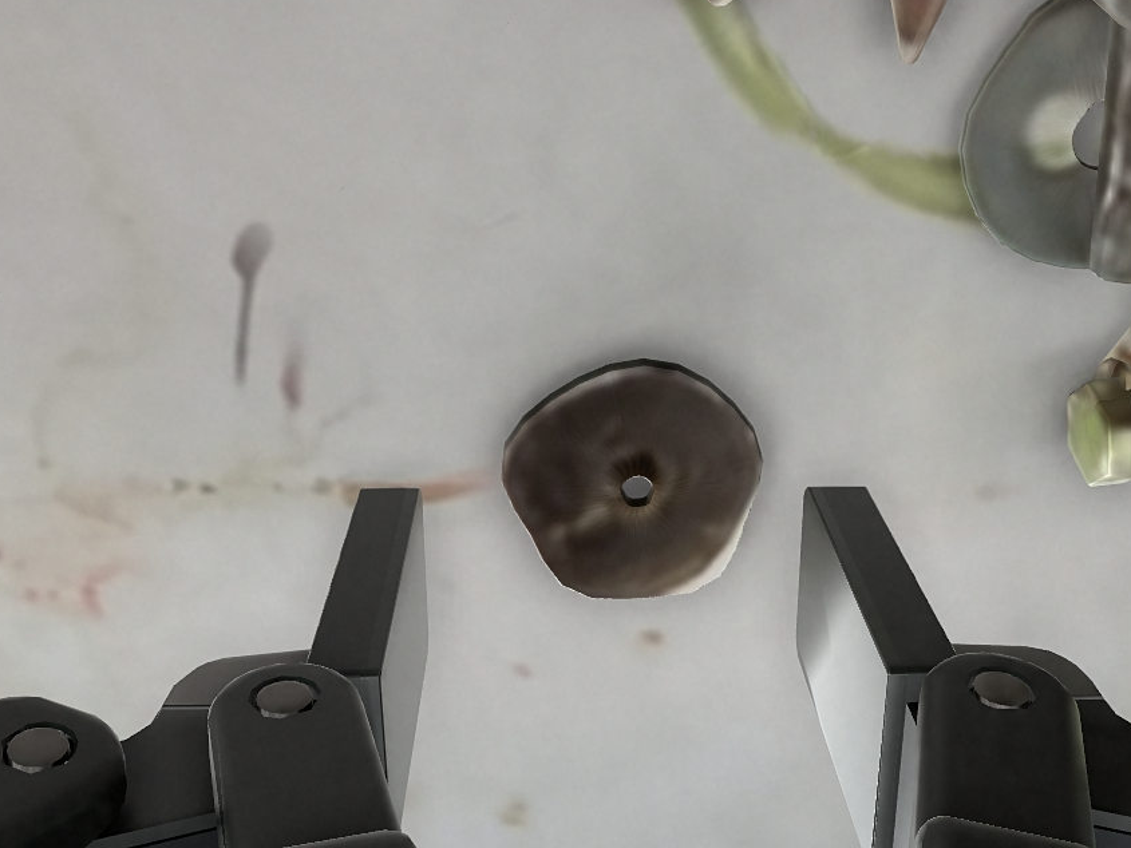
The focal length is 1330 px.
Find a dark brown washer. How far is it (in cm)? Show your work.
Position in the image: (695, 438)
Edge pixels: (532, 542), (748, 420)
Apparent span = sqrt((748 - 532)^2 + (542 - 420)^2) = 248 px
True span: about 3.2 cm
Depth = focal length * true span / apparent span = 1330 * 3.2 / 248 = 17.2 cm
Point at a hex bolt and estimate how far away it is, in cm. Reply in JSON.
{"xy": [1114, 432], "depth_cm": 15.7}
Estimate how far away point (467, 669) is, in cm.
18.2
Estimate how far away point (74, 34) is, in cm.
15.4
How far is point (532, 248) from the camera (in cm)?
16.2
